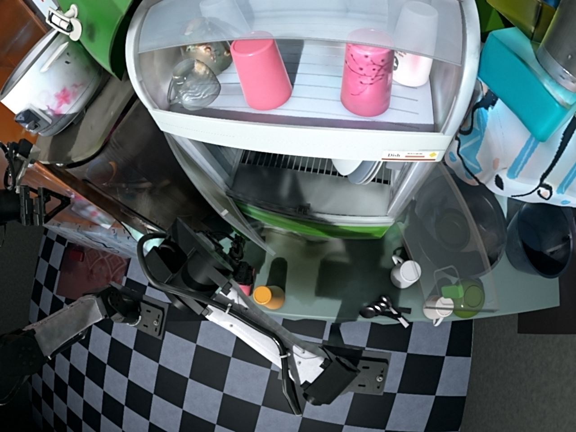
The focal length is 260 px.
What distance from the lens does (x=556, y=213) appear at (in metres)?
0.613

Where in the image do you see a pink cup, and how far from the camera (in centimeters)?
(255, 59), 29.5 centimeters

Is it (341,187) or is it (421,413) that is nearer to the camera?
(341,187)

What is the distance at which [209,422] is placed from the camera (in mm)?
1399

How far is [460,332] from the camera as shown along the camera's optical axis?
135.3cm

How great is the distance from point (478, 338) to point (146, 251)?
2.186 m

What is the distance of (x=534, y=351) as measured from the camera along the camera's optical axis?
702mm

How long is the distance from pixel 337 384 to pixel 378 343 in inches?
51.73

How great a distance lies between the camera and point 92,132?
0.395 meters

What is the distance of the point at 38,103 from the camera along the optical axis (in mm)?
321

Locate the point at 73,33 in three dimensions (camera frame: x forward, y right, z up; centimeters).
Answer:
(27.1, -37.3, 31.8)

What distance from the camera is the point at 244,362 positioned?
5.023 ft

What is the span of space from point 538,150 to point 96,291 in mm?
764

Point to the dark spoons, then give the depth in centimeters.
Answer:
(374, 312), 75.5 centimeters

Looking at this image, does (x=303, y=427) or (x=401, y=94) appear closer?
(x=401, y=94)

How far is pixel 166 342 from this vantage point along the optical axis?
5.420 feet

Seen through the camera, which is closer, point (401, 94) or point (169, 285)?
point (169, 285)

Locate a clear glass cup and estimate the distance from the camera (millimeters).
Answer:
[186,84], 362 millimeters

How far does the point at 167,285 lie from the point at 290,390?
8.68 inches

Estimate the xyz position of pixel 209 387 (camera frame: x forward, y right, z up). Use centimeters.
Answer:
(149.6, -54.2, -117.7)
